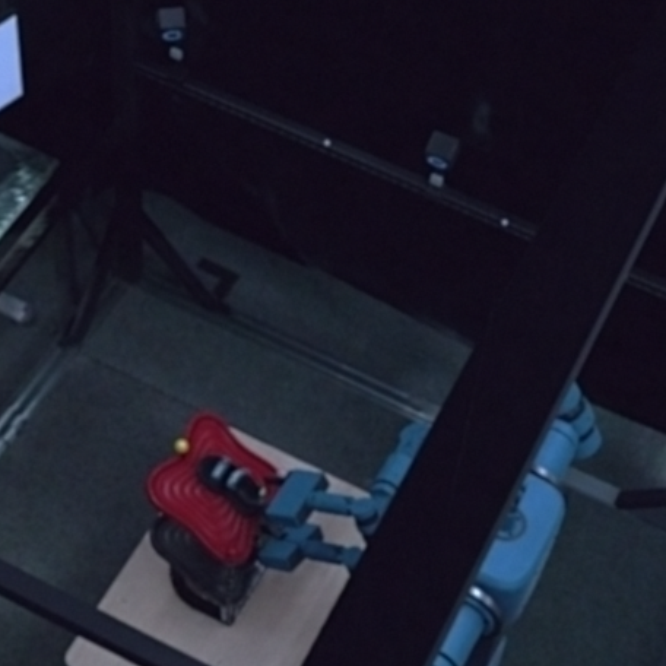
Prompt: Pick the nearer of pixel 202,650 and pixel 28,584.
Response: pixel 28,584

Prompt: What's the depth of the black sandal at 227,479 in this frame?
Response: around 441 cm

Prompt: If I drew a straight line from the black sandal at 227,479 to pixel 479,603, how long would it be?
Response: around 81 cm

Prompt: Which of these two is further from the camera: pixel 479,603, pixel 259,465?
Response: pixel 259,465

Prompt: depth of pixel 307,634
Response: around 462 cm

